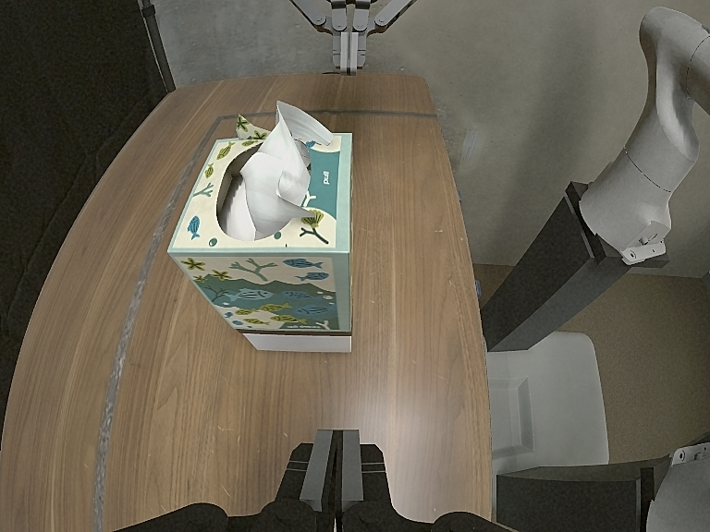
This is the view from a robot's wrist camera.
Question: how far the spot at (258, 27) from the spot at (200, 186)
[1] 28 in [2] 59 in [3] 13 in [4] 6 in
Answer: 1

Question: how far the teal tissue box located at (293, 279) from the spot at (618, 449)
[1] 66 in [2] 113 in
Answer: 1

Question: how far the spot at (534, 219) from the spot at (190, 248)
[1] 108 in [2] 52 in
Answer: 2

